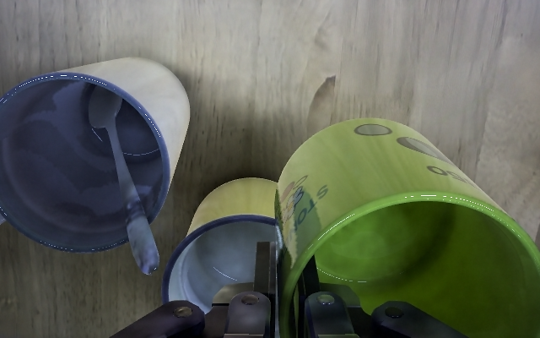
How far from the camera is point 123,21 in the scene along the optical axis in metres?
0.36

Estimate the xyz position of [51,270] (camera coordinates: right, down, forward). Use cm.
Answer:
(-15.7, 7.3, 40.9)

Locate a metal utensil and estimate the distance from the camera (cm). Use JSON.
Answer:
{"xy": [147, 247], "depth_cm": 24.5}

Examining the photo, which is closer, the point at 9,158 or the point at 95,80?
the point at 95,80

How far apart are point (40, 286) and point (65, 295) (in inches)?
0.74

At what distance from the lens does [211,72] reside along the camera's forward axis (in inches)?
14.42

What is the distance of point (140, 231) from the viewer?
25.2 cm

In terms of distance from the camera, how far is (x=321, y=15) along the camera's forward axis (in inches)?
13.99

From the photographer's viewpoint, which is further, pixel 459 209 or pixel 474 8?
pixel 474 8

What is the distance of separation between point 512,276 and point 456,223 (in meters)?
0.06

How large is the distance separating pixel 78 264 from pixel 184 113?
15.3cm

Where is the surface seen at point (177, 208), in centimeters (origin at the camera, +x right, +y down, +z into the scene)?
(-6.4, 2.7, 39.4)

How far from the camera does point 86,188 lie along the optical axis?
0.32 metres

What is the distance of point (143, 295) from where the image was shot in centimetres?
41.5

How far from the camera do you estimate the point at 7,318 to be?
1.383 feet

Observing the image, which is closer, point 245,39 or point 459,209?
point 459,209

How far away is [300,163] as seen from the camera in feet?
0.78

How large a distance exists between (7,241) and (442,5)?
33.3 centimetres
